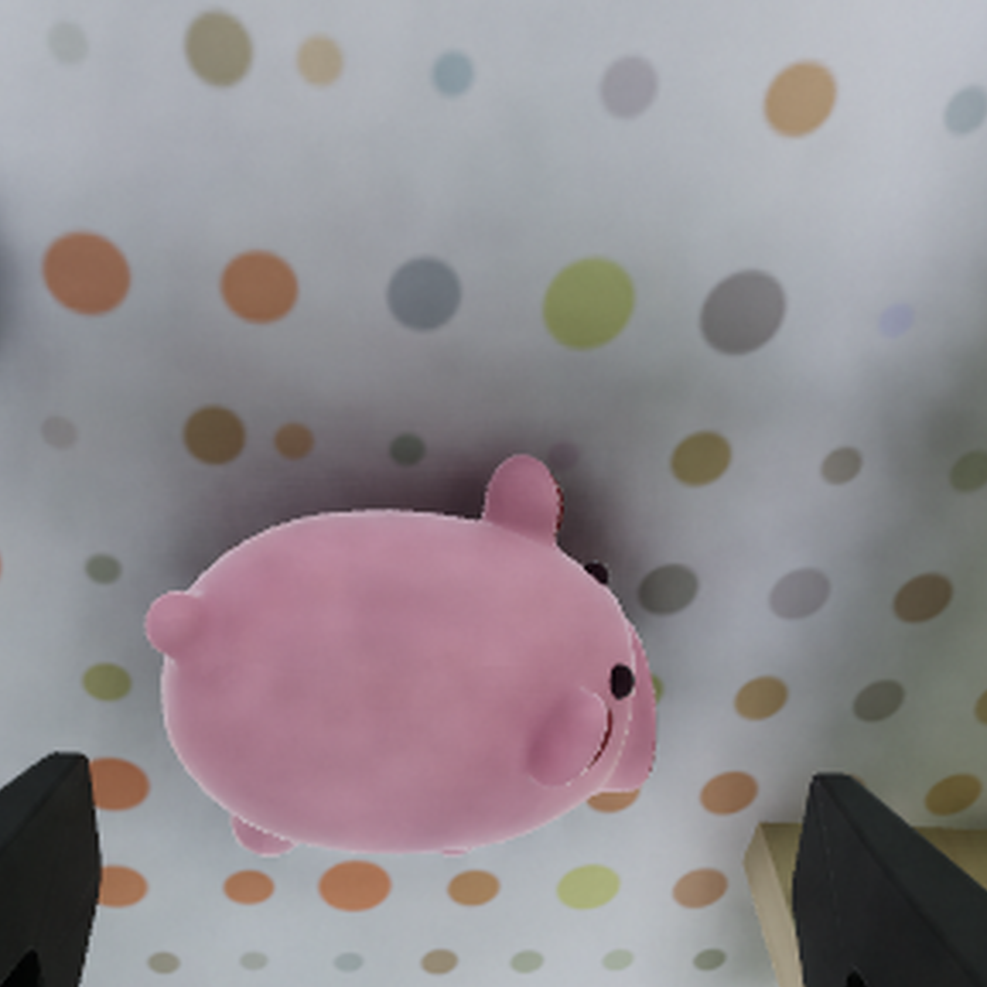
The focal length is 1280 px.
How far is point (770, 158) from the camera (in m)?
0.114
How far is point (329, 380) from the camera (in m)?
0.123
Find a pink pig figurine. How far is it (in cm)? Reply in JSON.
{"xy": [350, 657], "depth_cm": 10.8}
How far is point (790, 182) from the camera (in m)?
0.116
